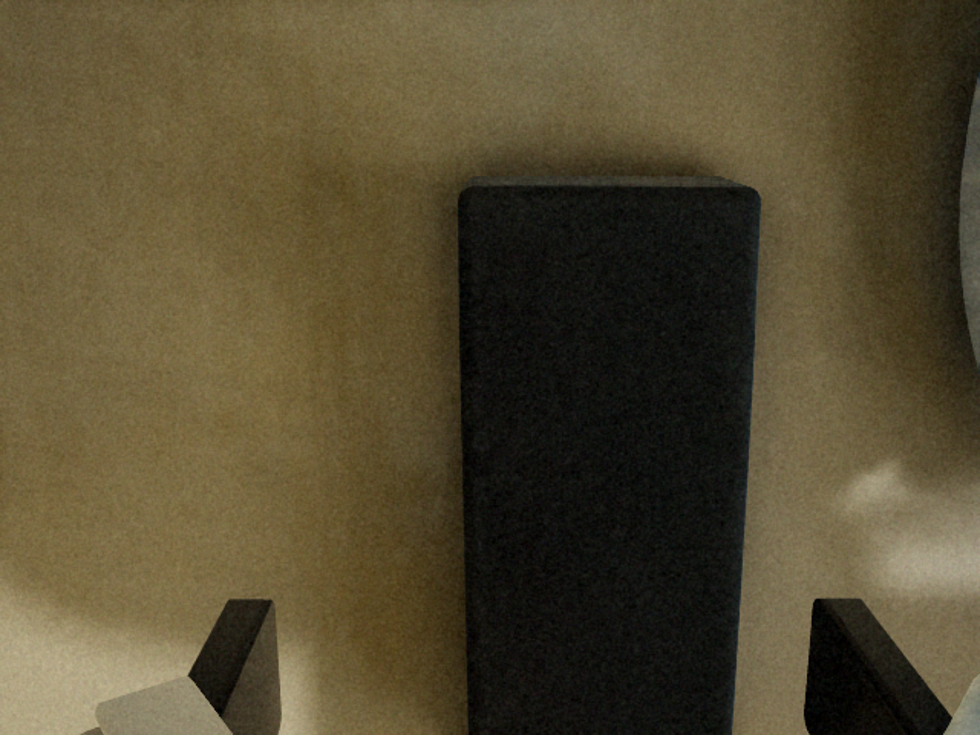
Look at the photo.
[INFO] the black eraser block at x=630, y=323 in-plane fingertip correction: right 1.5 cm; up 4.7 cm
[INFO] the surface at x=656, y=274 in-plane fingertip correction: right 1.9 cm; up 5.5 cm
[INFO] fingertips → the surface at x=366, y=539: 5.6 cm
